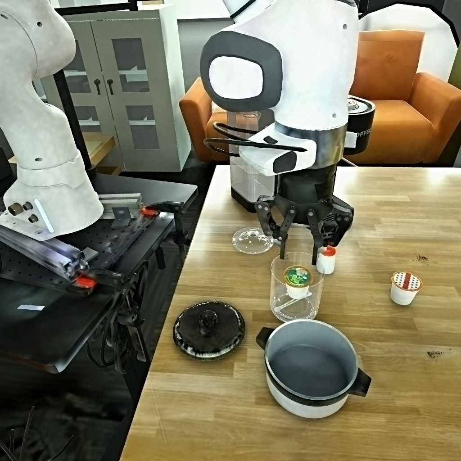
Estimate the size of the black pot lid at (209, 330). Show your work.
True size ~ 12.2 cm
Edges: (172, 330), (245, 330)
Size in pixels = 245 - 172 = 73 px
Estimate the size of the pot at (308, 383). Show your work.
True size ~ 13.1 cm
Edges: (268, 385), (350, 342)
Size in pixels = sqrt((350 - 268)**2 + (385 - 342)**2) = 93 px
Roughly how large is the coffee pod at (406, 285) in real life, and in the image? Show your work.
True size ~ 5.9 cm
Edges: (406, 304), (407, 271)
Size in pixels = sqrt((407 - 406)**2 + (304 - 271)**2) = 33 px
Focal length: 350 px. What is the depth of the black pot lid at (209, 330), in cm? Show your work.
Depth = focal length * true size / size in pixels = 350 * 12.2 / 73 = 58.5 cm
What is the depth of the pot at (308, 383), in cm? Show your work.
Depth = focal length * true size / size in pixels = 350 * 13.1 / 93 = 49.3 cm
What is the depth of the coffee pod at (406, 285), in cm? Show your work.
Depth = focal length * true size / size in pixels = 350 * 5.9 / 33 = 62.6 cm
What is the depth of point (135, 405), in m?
1.162
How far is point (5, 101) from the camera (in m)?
0.555
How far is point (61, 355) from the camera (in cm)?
55.5
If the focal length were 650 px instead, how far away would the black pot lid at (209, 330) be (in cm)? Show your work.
Depth = focal length * true size / size in pixels = 650 * 12.2 / 73 = 108.6 cm
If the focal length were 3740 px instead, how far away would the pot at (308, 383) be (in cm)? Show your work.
Depth = focal length * true size / size in pixels = 3740 * 13.1 / 93 = 526.8 cm
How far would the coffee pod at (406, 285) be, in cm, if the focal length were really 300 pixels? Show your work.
Depth = focal length * true size / size in pixels = 300 * 5.9 / 33 = 53.6 cm
